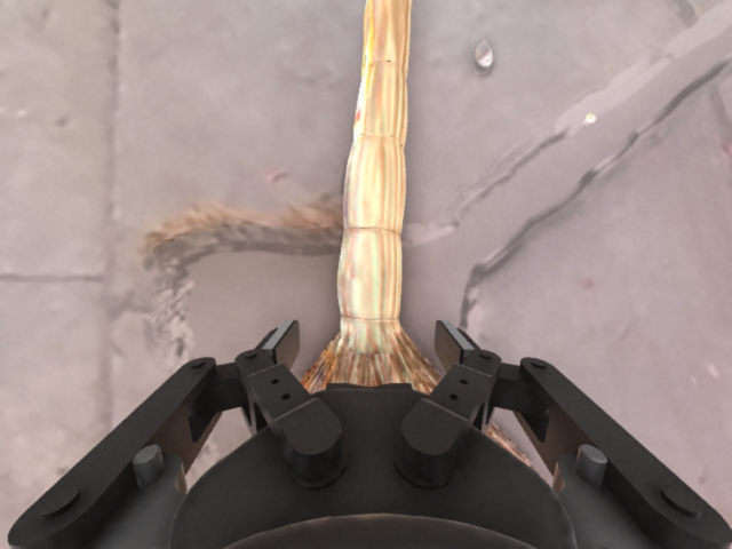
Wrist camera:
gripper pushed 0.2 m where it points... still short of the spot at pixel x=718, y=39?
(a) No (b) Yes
(a) No
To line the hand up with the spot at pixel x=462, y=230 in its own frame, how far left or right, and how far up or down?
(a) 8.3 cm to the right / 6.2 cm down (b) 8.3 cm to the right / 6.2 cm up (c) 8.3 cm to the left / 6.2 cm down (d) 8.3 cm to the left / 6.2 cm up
(b) 8.3 cm to the right / 6.2 cm up
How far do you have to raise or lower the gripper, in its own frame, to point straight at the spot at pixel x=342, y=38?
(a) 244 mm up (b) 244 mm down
(a) 244 mm up
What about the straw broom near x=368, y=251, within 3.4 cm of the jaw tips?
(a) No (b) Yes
(a) No
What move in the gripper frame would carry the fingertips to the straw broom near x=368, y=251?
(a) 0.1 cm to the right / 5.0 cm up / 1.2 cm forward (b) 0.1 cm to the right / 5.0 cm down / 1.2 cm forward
(a) 0.1 cm to the right / 5.0 cm up / 1.2 cm forward
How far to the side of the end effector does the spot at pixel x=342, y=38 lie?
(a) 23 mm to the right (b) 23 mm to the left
(b) 23 mm to the left
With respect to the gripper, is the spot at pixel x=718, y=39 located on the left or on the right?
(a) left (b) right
(b) right
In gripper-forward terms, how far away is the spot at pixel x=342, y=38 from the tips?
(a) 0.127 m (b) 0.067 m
(a) 0.127 m
